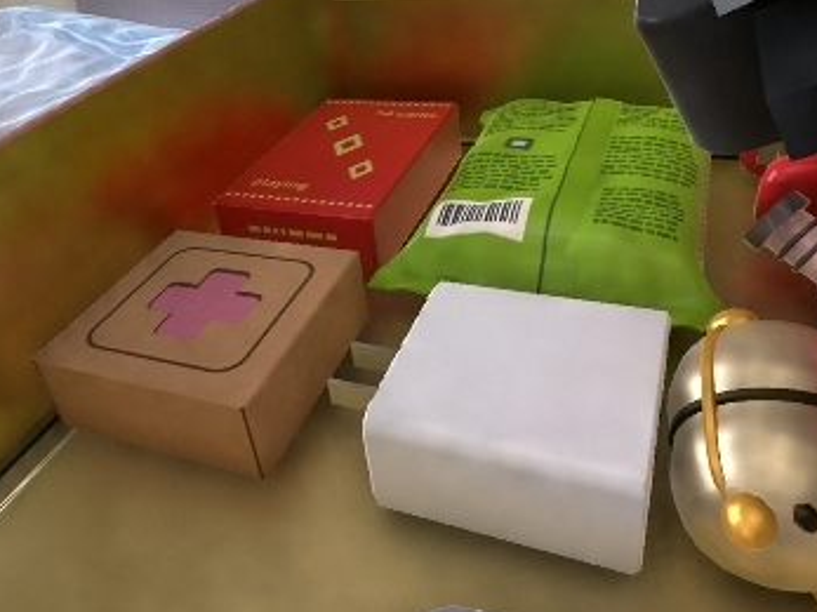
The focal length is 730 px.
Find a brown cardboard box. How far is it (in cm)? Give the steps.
Position in the image: (281, 316)
Opposite edges: (89, 306), (334, 372)
Apparent size = sqrt((334 - 89)^2 + (372 - 306)^2) = 254 px
Actual size: about 6.4 cm
Distance from the camera = focal length * actual size / apparent size = 730 * 6.4 / 254 = 18.4 cm
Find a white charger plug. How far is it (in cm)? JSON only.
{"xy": [542, 436], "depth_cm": 12.5}
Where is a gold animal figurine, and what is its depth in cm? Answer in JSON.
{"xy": [768, 453], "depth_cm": 11.3}
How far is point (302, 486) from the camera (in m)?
0.156
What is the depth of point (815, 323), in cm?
17.6
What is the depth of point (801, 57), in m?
0.073
